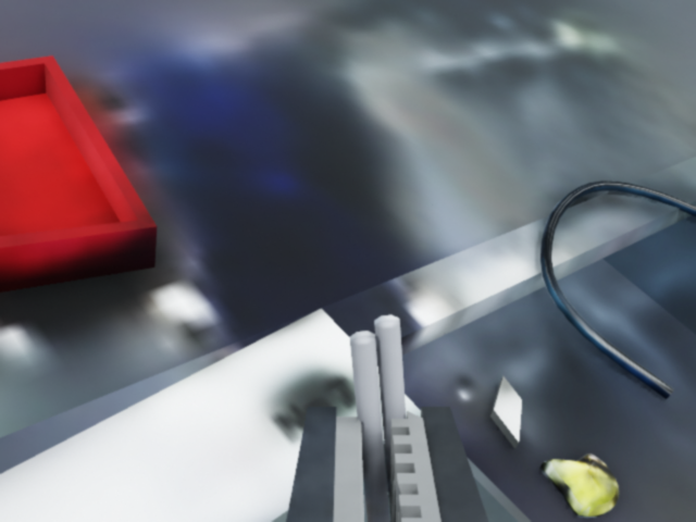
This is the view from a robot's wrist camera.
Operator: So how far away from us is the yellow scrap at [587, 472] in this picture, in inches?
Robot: 17.1 in.
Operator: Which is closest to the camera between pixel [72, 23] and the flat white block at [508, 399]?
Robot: The flat white block at [508, 399].
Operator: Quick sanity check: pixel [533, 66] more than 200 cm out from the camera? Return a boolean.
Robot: False
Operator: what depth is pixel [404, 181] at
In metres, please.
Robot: 0.612 m.
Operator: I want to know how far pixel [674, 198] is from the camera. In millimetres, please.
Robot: 656 mm.
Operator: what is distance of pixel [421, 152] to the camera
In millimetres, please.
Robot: 647 mm.
